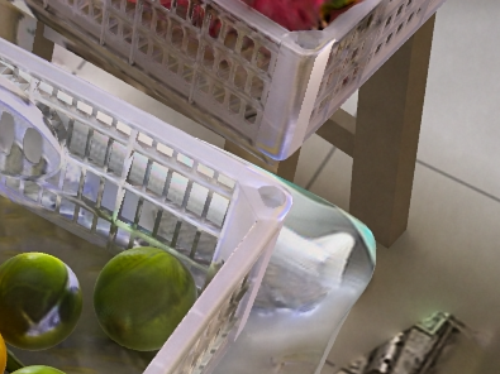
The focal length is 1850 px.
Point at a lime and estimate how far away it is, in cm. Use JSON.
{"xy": [29, 287], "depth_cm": 109.2}
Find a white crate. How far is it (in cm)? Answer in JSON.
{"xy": [181, 58], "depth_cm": 150.8}
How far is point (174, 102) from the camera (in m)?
1.570
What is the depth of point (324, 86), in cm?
148.2
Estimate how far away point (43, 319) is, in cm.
109.3
